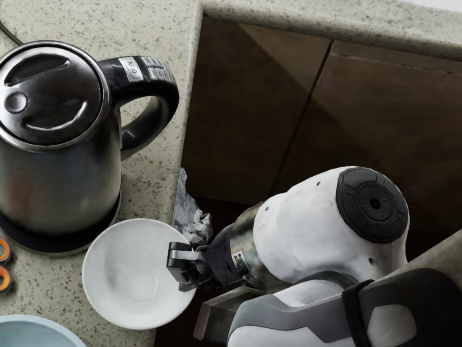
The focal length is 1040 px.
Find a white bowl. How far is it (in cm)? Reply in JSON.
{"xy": [139, 301], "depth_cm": 118.0}
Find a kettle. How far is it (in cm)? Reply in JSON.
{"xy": [48, 143], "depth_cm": 100.0}
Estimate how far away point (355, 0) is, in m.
1.383
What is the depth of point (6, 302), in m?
1.177
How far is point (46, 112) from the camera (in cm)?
100.7
